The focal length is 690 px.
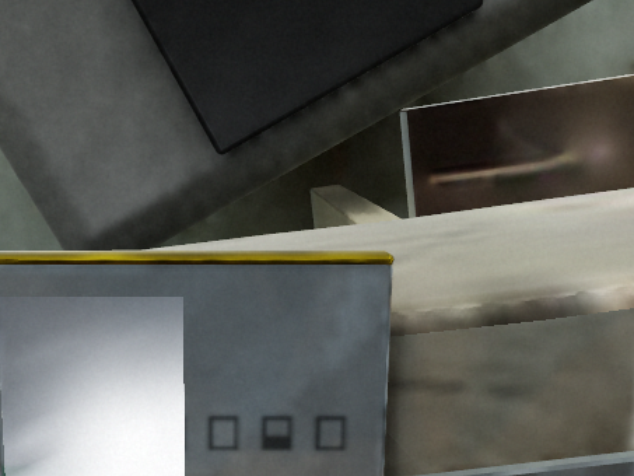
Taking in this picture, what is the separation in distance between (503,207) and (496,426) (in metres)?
0.092

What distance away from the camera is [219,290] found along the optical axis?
4.37 inches

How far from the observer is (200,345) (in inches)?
4.40

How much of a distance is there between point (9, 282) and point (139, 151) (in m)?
0.370

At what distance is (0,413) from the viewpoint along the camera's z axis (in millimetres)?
108

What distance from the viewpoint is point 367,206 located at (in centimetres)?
54.5

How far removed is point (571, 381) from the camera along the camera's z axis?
0.129m

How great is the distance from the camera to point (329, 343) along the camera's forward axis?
0.377 feet

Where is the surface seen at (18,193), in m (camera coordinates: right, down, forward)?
(-0.293, -0.043, 0.642)

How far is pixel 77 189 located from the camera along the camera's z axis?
0.459 meters

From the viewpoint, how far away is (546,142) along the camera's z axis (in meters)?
0.344

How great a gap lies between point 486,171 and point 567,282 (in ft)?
0.714

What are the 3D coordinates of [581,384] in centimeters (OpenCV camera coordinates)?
(4.5, 2.6, 12.9)

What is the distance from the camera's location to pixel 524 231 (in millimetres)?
172

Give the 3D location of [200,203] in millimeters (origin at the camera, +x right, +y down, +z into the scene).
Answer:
(-84, -24, 484)
